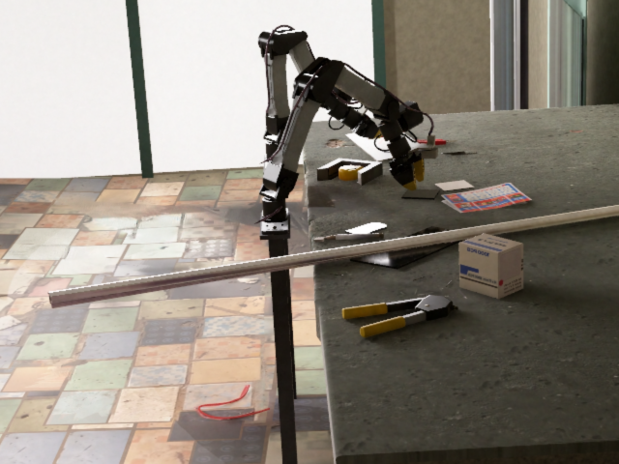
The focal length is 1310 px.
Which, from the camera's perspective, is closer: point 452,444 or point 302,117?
point 452,444

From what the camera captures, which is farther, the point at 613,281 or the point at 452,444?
the point at 613,281

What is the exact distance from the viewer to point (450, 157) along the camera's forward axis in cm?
408.1

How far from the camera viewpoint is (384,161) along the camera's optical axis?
160.07 inches

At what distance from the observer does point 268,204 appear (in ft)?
11.406

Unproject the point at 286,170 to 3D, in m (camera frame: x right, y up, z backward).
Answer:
(-0.060, 0.162, -3.464)

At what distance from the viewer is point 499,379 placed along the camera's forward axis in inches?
98.81

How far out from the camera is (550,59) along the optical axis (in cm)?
545.9

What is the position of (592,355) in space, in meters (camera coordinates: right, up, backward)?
(0.559, -0.244, -2.595)

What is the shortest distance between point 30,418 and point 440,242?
5.682 ft

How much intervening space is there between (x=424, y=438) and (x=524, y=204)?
140.2 centimetres

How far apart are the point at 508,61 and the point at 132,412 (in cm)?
221.5

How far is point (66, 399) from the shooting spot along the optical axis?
443.2 centimetres

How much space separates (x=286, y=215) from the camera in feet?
11.549

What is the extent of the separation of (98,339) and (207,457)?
43.09 inches

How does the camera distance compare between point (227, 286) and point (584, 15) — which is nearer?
point (584, 15)

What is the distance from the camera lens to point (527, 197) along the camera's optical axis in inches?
141.40
